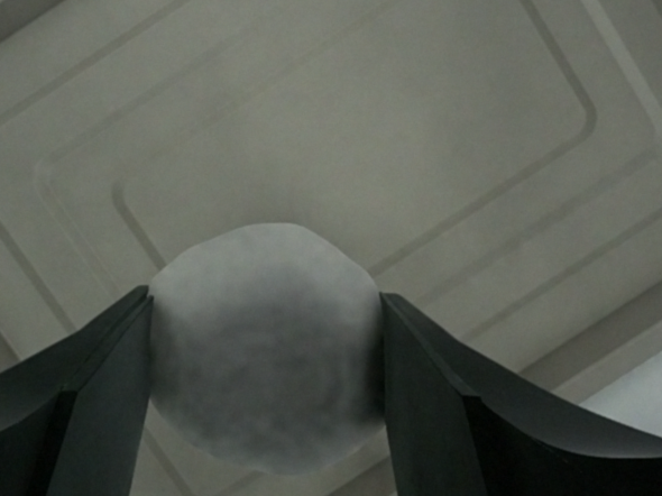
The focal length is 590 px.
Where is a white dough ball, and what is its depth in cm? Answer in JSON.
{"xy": [246, 361], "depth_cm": 12.6}
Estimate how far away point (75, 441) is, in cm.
8.6
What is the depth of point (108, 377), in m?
0.101
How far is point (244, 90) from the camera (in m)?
0.230
